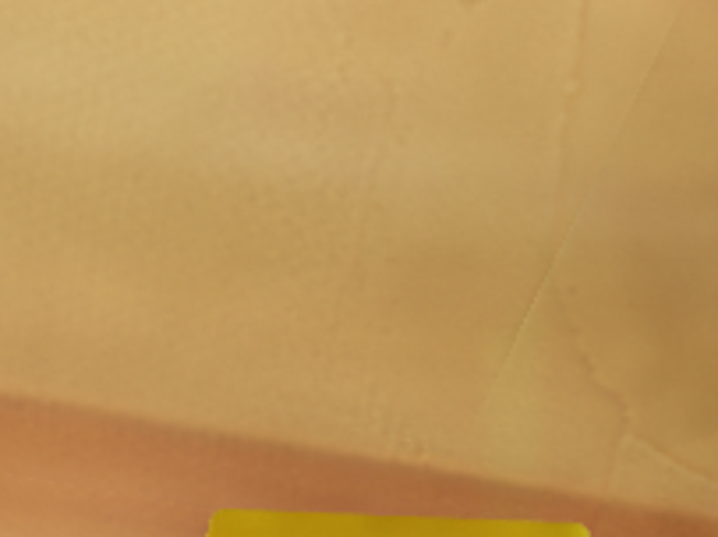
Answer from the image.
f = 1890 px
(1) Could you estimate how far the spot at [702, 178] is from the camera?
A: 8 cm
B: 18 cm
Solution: B
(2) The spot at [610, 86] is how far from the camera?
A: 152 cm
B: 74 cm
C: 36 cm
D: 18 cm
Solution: D
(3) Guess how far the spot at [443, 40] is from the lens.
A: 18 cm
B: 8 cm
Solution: A
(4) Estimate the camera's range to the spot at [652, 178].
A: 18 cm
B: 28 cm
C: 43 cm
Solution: A
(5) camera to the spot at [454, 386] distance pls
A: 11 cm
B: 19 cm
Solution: B
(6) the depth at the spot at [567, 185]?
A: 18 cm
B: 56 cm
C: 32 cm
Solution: A
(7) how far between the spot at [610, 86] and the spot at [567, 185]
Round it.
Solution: 1 cm
